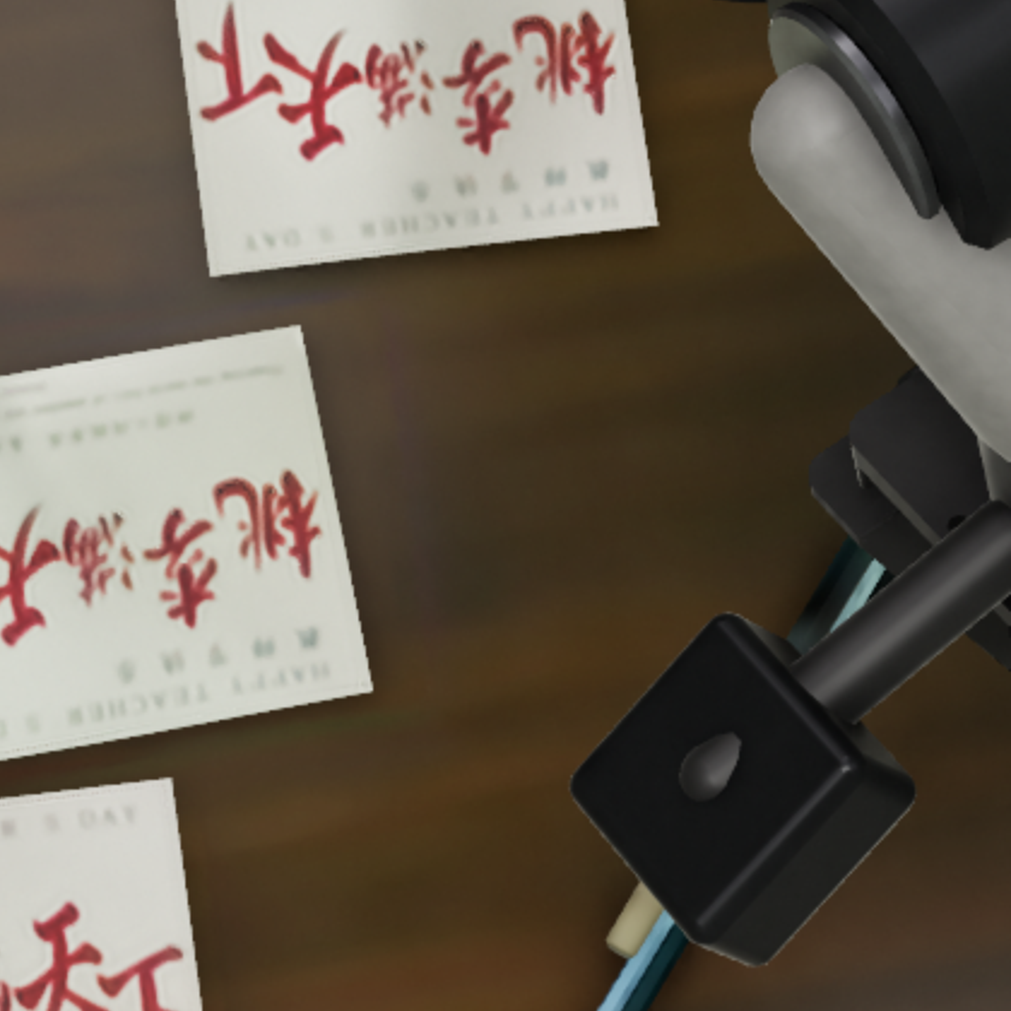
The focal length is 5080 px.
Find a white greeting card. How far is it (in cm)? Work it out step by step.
Position in the image: (497, 83)
Edges: (188, 98), (630, 47)
Span in the image = sqrt((630 - 188)^2 + (98 - 47)^2) = 445 px
True span: about 10.7 cm
Distance from the camera = focal length * true span / span in the image = 5080 * 10.7 / 445 = 122.1 cm
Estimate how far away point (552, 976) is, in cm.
117.2
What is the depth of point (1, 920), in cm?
117.0
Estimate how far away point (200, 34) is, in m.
1.23
